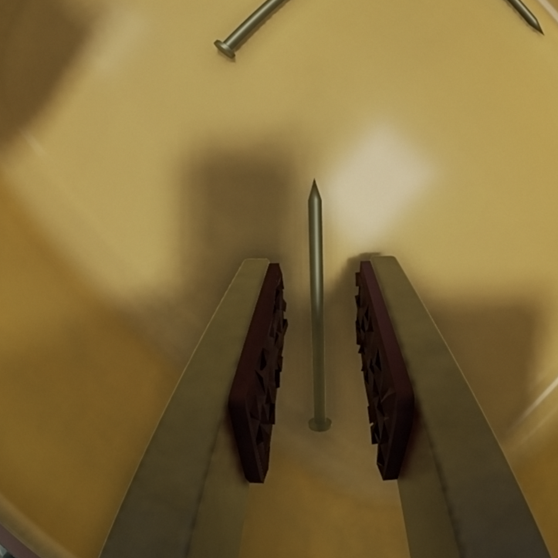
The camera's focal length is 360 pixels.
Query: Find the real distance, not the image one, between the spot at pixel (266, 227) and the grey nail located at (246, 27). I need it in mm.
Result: ~46 mm.
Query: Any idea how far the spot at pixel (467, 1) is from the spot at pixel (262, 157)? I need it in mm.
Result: ~67 mm.
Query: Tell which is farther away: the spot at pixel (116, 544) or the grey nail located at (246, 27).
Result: The grey nail located at (246, 27).
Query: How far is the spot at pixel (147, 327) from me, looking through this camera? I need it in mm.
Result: ~81 mm.
